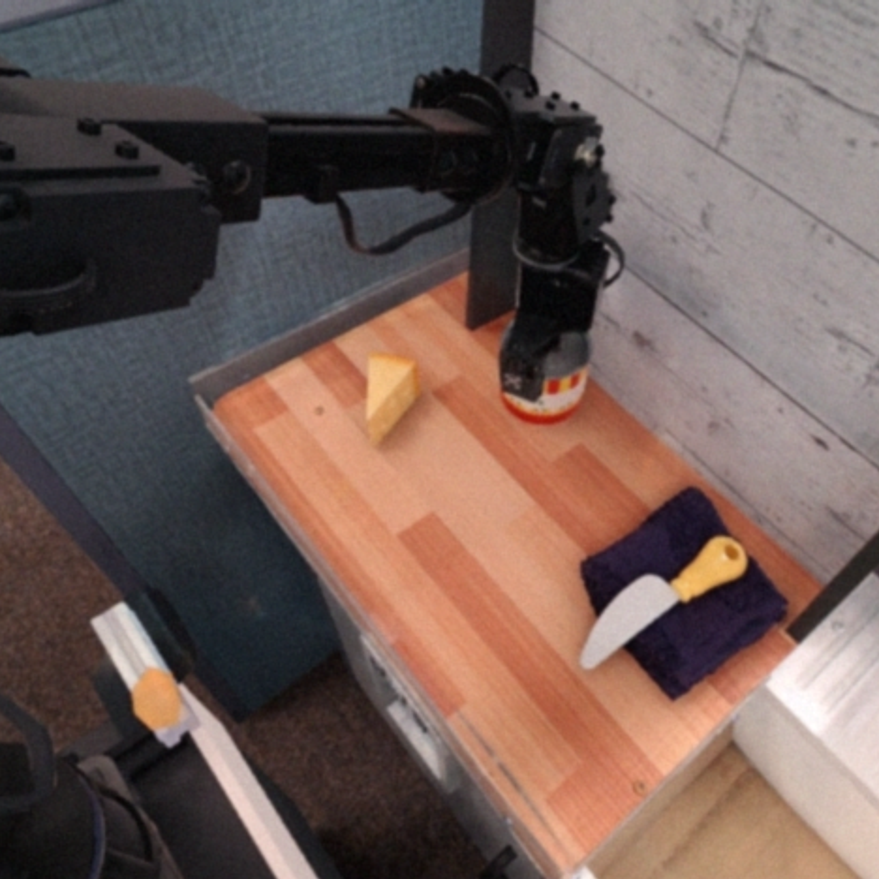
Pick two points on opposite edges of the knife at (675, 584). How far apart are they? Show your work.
Real size: about 11.7 cm
Opposite edges: (586, 641), (739, 545)
Size in the image = sqrt((739 - 586)^2 + (641 - 545)^2) = 181 px
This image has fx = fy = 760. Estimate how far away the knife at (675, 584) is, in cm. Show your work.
Depth = focal length * real size / size in the image = 760 * 11.7 / 181 = 49.1 cm
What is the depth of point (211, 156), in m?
0.201
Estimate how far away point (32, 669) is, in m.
0.945
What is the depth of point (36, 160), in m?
0.140
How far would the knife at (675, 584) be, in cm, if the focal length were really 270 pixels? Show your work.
Depth = focal length * real size / size in the image = 270 * 11.7 / 181 = 17.5 cm
